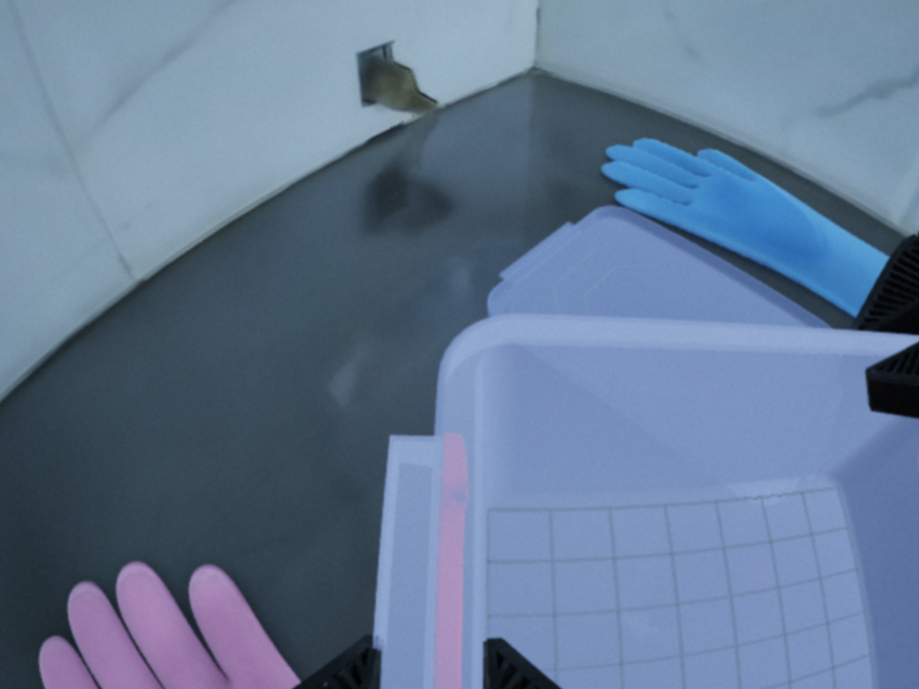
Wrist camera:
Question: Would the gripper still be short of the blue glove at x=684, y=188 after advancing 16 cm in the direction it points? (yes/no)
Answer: Yes.

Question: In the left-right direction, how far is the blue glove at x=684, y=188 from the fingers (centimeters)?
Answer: 18 cm right.

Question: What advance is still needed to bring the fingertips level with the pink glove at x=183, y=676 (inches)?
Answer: 2 in.

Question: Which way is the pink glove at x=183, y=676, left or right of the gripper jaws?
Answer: Left.

